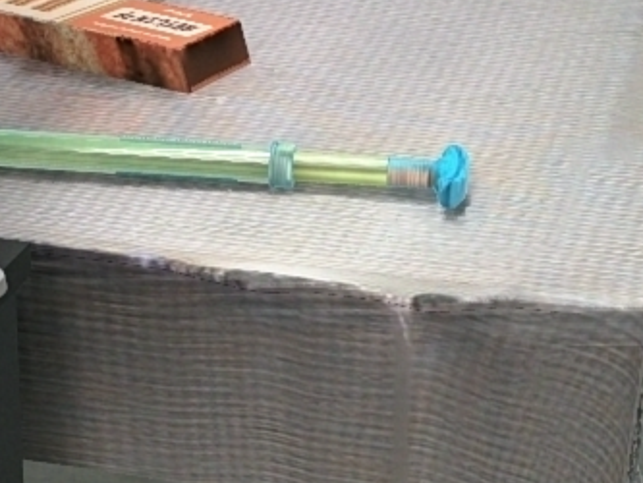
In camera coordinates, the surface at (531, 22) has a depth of 1.82 m.
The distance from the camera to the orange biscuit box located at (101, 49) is 1.68 m.
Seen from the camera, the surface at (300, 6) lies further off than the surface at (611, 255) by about 0.45 m.
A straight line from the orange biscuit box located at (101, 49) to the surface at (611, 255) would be 0.47 m long.
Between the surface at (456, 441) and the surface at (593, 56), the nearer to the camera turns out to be the surface at (456, 441).
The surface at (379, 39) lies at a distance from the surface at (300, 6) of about 0.10 m.
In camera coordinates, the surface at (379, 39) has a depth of 1.78 m.
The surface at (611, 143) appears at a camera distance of 1.58 m.
